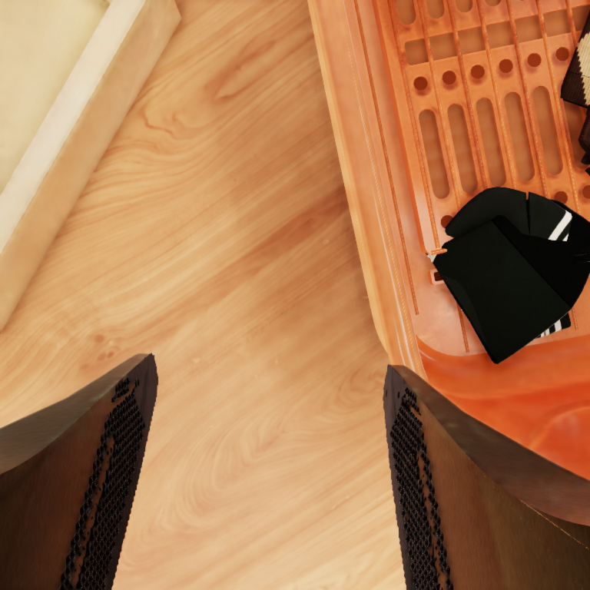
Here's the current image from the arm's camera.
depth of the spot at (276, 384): 36.4 cm.
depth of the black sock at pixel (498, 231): 33.5 cm.
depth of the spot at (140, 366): 13.4 cm.
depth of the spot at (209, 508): 36.5 cm.
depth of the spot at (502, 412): 30.6 cm.
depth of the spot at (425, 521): 11.2 cm.
